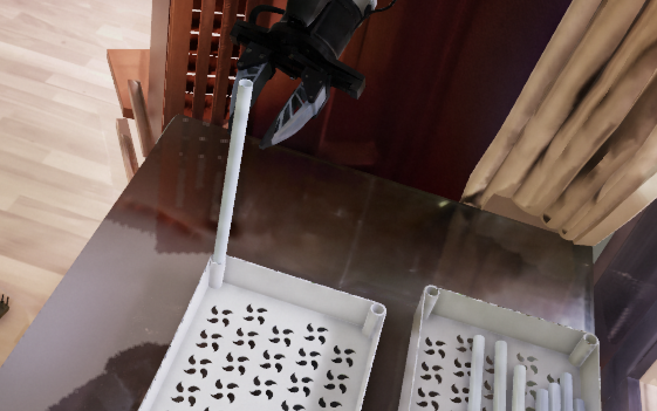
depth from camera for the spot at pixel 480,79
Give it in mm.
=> 1164 mm
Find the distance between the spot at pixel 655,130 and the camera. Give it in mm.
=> 776 mm
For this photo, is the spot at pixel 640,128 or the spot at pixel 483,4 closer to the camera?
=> The spot at pixel 640,128
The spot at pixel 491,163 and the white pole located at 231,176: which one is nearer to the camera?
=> The white pole located at 231,176
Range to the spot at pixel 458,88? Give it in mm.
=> 1165 mm
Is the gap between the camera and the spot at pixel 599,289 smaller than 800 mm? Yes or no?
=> No
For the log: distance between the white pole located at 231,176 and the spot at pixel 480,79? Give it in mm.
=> 548 mm
